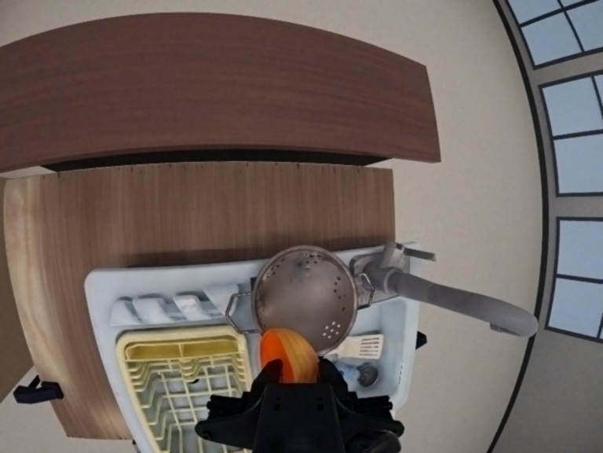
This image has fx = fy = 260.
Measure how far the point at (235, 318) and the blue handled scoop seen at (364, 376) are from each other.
261 mm.
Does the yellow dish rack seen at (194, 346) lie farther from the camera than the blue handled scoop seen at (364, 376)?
No.
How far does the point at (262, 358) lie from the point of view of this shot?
187 mm.
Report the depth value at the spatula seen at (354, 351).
354 mm.
